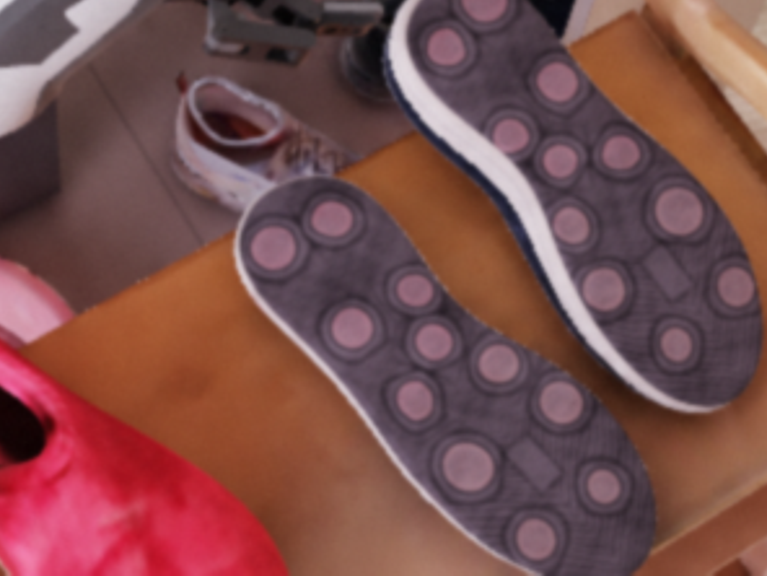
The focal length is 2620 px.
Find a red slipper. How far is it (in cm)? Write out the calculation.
Position in the image: (11, 424)
Endpoints: (0, 562), (99, 410)
Size in pixels = √((99 − 0)² + (562 − 410)²) = 181 px
True size ≈ 8.3 cm
Depth = focal length × true size ÷ size in pixels = 2620 × 8.3 ÷ 181 = 120.1 cm
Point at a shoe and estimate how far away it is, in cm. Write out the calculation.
Position in the image: (586, 237)
Endpoints: (516, 240), (651, 137)
Size in pixels = √((651 − 516)² + (240 − 137)²) = 170 px
True size ≈ 8.5 cm
Depth = focal length × true size ÷ size in pixels = 2620 × 8.5 ÷ 170 = 131.0 cm
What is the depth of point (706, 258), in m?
1.29
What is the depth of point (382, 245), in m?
1.29
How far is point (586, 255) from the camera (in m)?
1.29
